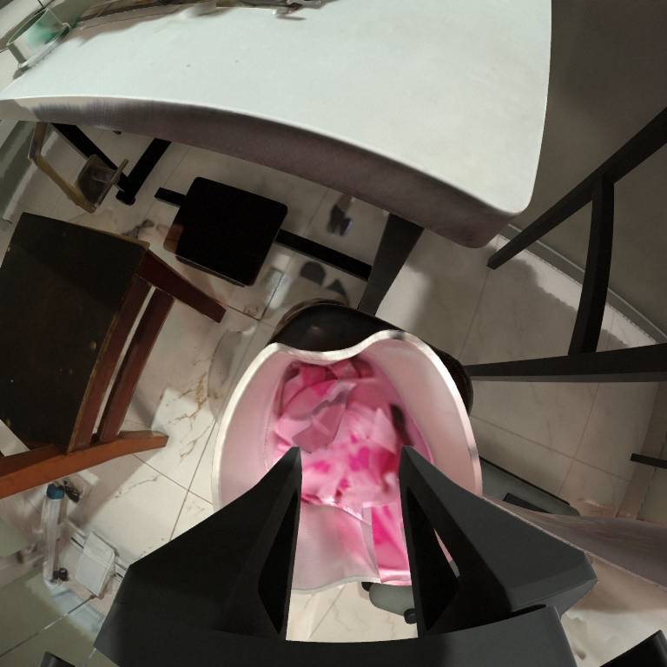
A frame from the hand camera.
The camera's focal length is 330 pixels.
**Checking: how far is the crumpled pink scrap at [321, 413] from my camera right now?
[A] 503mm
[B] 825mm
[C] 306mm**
C

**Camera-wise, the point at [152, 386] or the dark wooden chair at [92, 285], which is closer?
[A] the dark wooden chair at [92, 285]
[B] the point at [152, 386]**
A

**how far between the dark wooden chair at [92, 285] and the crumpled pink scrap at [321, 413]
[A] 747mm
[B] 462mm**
B

